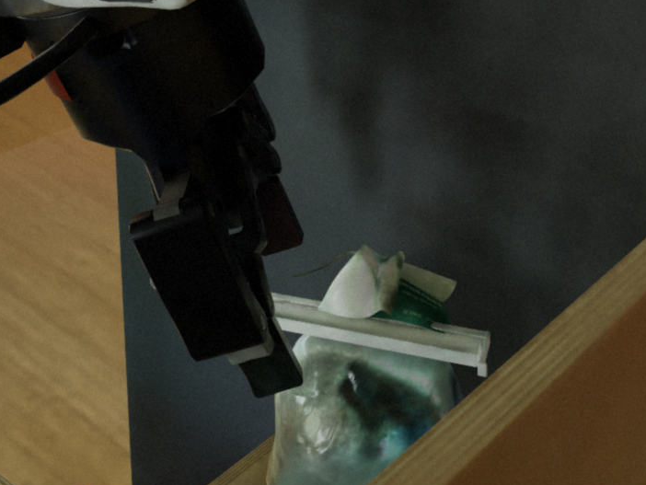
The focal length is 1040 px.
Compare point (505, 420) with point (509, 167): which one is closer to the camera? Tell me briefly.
Point (505, 420) is nearer.
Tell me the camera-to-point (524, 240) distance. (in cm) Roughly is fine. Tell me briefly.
It's roughly 46 centimeters from the lens.
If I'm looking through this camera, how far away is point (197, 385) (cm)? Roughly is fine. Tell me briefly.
It's 72 centimeters away.
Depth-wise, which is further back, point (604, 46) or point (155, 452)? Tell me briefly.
Farther: point (155, 452)
